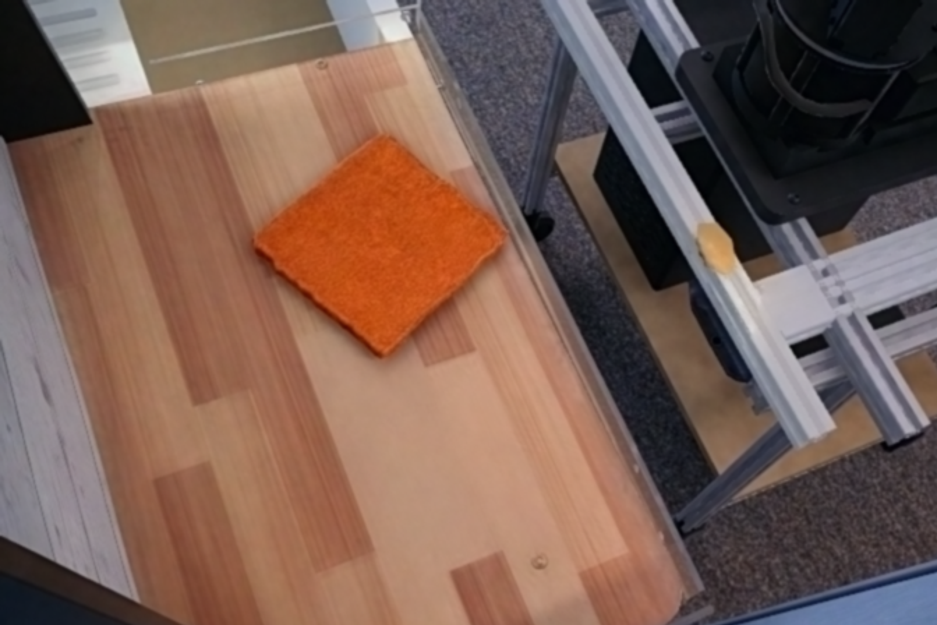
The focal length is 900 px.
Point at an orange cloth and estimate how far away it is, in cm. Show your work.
Location: (419, 235)
Edges: (320, 180), (441, 301)
Apparent size = √((441 − 320)² + (301 − 180)²) = 171 px
Actual size ≈ 10.2 cm
Distance = focal length × actual size / apparent size = 900 × 10.2 / 171 = 53.7 cm
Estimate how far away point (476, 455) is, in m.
0.472
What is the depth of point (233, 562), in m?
0.433
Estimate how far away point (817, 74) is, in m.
0.492
